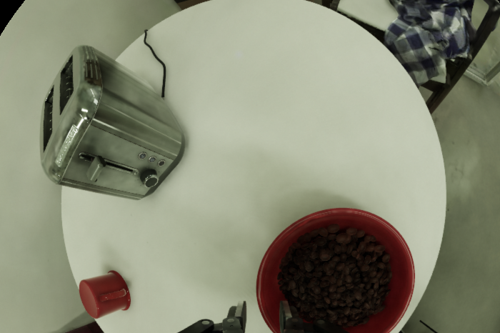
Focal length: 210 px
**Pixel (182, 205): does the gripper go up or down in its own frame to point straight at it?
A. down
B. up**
B

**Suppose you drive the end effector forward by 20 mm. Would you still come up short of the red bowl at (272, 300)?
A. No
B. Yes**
B

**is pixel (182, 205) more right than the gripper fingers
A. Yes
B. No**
B

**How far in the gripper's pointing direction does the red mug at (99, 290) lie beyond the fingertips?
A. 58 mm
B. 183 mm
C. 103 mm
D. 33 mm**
C

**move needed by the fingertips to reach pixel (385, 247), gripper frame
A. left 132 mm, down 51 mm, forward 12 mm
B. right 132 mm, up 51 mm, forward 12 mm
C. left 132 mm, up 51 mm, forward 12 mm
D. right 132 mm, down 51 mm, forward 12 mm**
B

